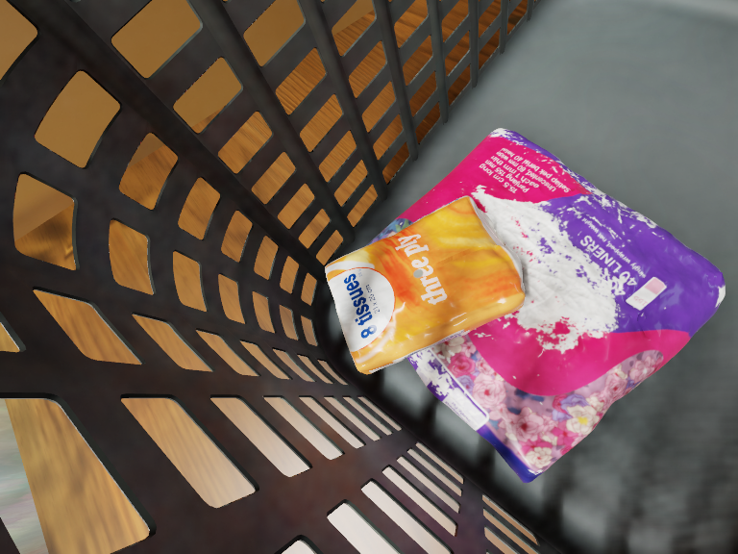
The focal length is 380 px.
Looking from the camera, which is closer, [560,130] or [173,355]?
[560,130]

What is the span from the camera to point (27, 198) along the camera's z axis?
13.53 inches

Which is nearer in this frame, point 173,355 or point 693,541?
point 693,541

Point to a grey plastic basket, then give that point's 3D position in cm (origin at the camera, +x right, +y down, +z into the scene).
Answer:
(640, 124), at (17.6, -9.9, 24.7)

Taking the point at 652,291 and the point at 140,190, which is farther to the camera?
the point at 140,190

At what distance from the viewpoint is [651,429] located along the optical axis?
0.187m

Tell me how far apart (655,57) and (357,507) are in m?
0.337

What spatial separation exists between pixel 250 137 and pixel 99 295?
29.8 cm

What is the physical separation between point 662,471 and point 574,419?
0.079m

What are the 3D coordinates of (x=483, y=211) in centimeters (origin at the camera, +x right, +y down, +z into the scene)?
(5.4, -3.1, 18.0)

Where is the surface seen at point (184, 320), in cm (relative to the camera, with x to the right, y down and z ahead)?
(-5.6, 1.3, 11.5)

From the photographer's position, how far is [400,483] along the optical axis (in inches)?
8.85

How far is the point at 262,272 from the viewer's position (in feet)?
0.975

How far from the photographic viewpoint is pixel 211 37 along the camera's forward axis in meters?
0.121

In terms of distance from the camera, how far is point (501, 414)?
0.149m

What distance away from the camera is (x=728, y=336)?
194mm

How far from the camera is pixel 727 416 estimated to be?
18.2 centimetres

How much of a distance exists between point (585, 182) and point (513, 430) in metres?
0.121
